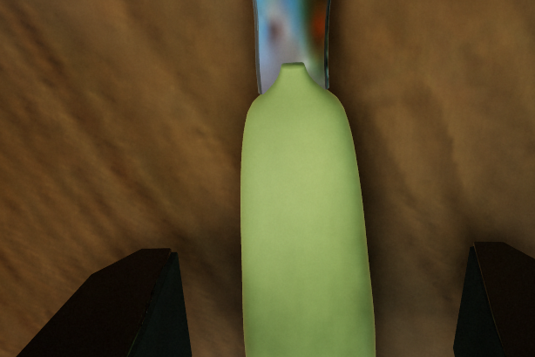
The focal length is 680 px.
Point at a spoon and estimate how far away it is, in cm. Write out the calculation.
Pixel: (312, 191)
Edges: (240, 190), (360, 187)
Size in pixels = sqrt((360 - 240)^2 + (190 - 187)^2) = 120 px
Physical size: about 1.7 cm
Depth = focal length * physical size / size in pixels = 680 * 1.7 / 120 = 9.6 cm
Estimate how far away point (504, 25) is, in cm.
9.4
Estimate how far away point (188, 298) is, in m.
0.121
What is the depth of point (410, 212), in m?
0.111
